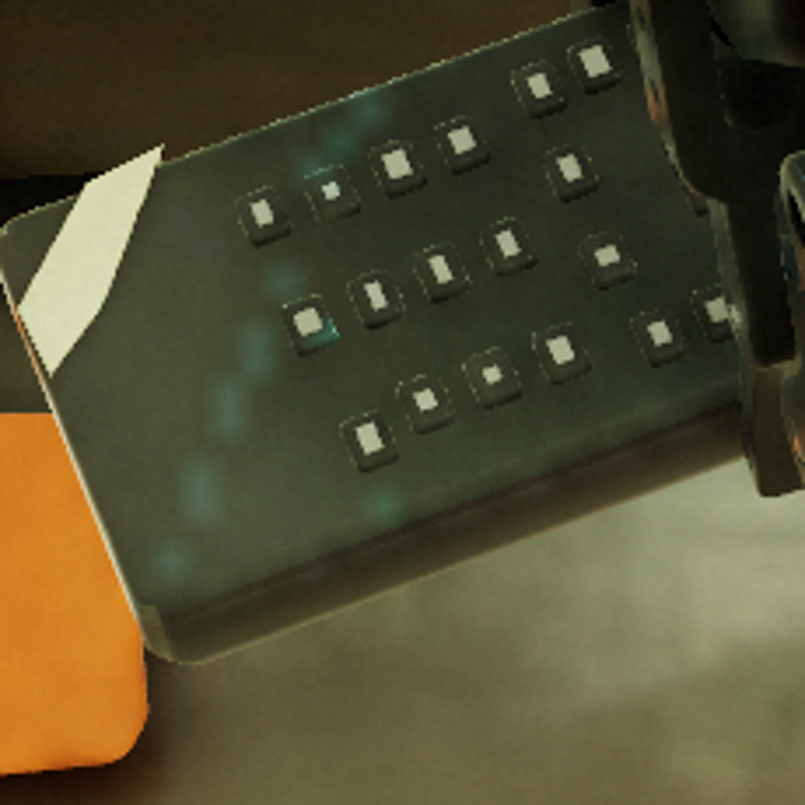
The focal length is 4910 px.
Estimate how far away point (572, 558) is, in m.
0.681
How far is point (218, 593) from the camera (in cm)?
50.5
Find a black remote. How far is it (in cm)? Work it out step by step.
Position in the image: (428, 397)
Opposite edges: (304, 112), (474, 559)
Size in the image = √((474 - 304)² + (559 - 112)²) = 478 px
Actual size ≈ 5.3 cm
Distance = focal length · actual size / size in the image = 4910 · 5.3 / 478 = 54.4 cm
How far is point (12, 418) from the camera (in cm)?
68.0
